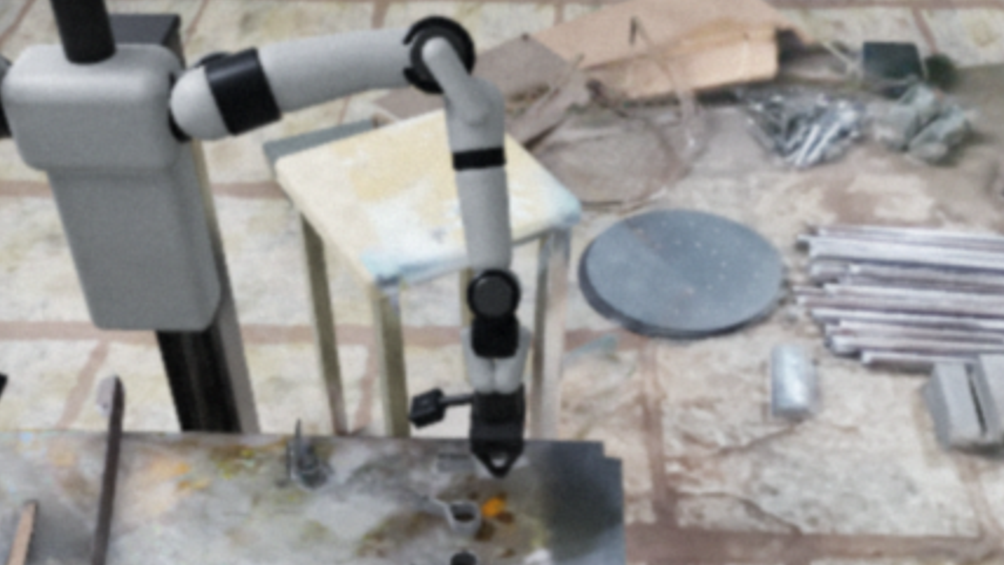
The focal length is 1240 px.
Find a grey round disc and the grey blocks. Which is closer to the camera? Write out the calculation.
Grey round disc: pixel (693, 284), depth ≈ 313.6 cm
Grey blocks: pixel (979, 406), depth ≈ 277.0 cm
Comparison: 277.0 < 313.6
Closer: grey blocks
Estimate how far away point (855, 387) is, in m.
2.872
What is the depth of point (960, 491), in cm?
263.0
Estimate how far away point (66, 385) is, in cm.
288.0
